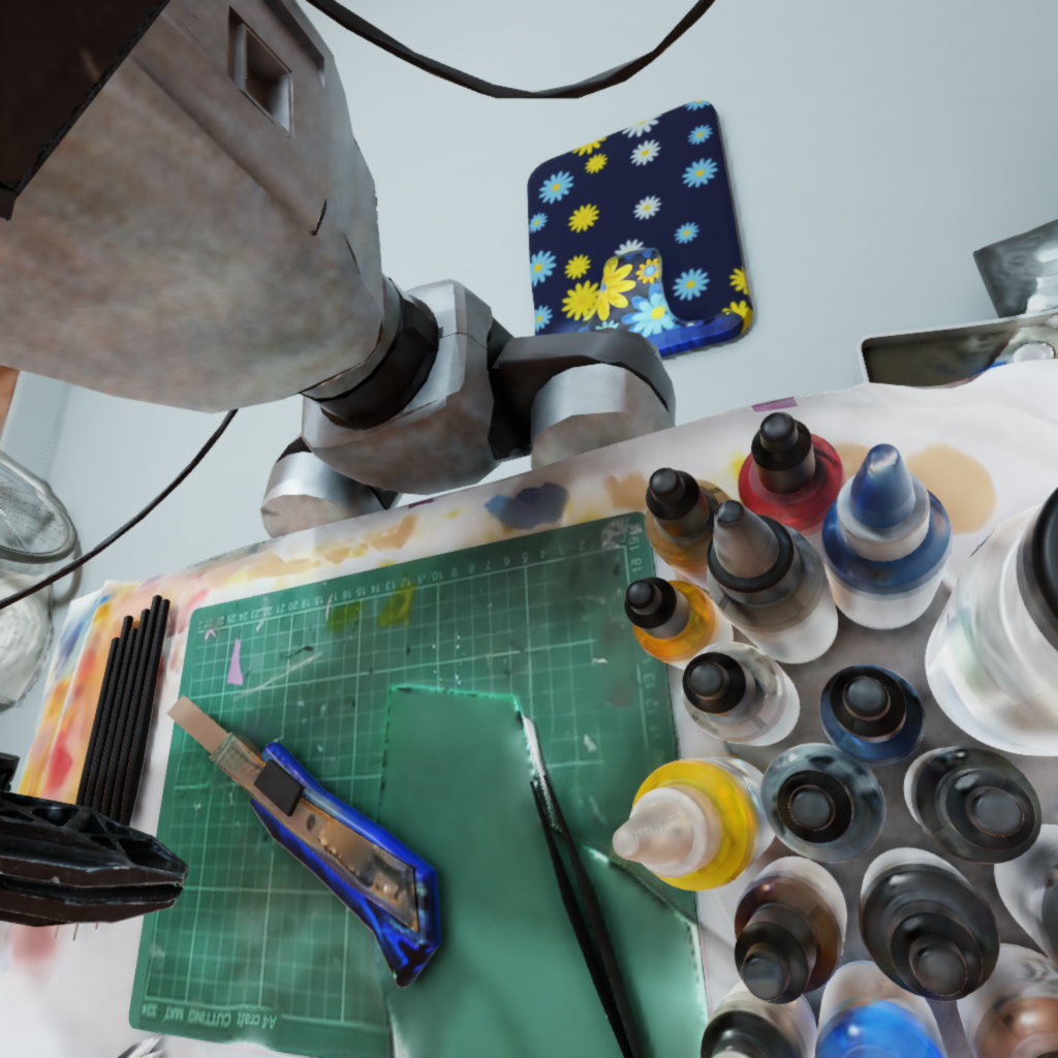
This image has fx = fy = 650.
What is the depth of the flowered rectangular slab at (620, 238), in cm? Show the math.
Physical size ≈ 41.6 cm
Edges: (529, 255), (737, 218)
Apparent size = √((737 − 529)² + (255 − 218)²) = 211 px
Distance = focal length × physical size / apparent size = 650 × 41.6 / 211 = 128.2 cm
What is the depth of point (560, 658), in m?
0.288
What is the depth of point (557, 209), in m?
1.355
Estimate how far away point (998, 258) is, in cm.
84.6
